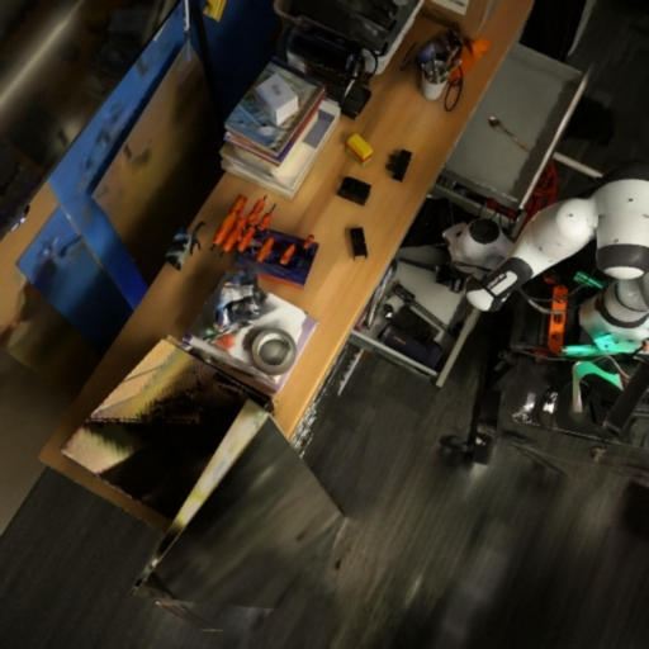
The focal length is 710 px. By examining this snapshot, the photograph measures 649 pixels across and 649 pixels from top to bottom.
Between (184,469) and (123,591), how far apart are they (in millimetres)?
1231

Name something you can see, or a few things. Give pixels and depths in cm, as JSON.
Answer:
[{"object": "white book", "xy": [288, 178], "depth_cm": 187.5}, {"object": "small white box", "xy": [280, 110], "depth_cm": 174.7}]

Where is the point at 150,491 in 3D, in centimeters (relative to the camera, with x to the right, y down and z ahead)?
(-36.3, 34.7, 148.8)

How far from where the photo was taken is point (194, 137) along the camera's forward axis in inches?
90.15

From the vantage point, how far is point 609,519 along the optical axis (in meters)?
2.601

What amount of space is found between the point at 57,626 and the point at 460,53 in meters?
2.274

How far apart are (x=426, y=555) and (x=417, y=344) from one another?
100.6 centimetres

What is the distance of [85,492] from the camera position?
2.585m

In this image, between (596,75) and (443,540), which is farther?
(596,75)

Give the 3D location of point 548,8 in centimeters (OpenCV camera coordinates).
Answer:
(86.9, -122.8, 277.5)

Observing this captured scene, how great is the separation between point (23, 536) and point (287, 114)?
5.816 feet

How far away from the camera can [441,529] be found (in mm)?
2576

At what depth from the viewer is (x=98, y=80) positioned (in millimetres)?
1428

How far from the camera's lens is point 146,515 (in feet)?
5.456

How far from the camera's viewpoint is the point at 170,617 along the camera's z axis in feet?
8.082

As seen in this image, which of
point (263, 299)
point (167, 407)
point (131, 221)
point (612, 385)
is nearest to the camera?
point (167, 407)

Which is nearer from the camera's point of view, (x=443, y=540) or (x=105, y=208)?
(x=105, y=208)

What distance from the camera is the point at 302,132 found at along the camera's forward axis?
6.147 feet
